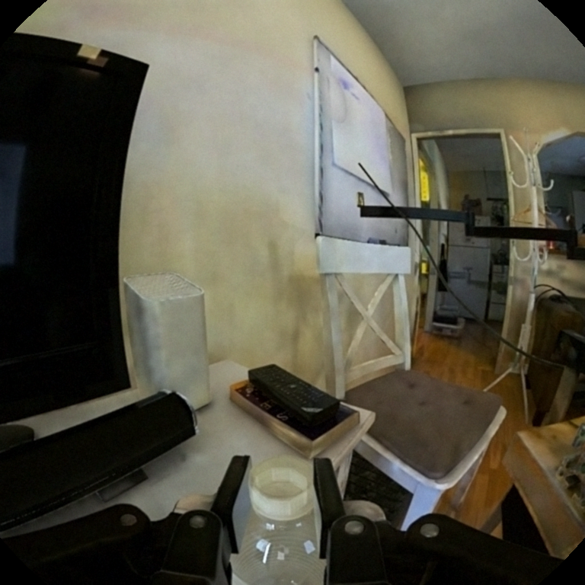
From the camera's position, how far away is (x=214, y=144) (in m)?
0.532

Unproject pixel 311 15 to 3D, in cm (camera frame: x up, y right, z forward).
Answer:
(129.0, 9.0, 73.3)

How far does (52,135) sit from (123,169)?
12.4 centimetres

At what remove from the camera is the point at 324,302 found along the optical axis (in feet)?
2.336

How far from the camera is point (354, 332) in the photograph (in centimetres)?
121.1

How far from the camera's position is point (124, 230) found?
40.9 cm

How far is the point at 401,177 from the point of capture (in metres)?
1.631

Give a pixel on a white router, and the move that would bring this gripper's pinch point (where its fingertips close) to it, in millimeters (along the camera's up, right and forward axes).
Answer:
(171, 336), offset (15, -159, 238)

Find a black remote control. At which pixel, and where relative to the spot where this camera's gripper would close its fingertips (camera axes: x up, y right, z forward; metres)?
(276, 387), offset (-0.062, -0.018, 0.274)

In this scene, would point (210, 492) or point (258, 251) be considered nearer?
point (210, 492)

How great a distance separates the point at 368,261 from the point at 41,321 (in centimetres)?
82.1

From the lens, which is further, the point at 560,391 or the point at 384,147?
the point at 384,147

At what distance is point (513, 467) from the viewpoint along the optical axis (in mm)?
110

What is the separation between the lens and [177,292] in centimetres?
35.2

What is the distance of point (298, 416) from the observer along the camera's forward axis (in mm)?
314

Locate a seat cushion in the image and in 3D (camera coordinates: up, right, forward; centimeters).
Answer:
(429, 423), at (-32.4, 33.9, 53.6)

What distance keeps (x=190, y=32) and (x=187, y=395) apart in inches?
32.23

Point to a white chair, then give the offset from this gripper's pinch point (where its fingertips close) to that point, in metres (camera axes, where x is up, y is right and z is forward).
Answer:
(338,254), offset (0.182, 0.134, 0.637)

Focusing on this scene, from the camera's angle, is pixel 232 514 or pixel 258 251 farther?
pixel 258 251

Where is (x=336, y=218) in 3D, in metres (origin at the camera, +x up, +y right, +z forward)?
(0.282, 0.168, 0.974)

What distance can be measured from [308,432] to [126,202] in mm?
487

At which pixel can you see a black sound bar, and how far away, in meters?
(132, 430), 0.212 meters
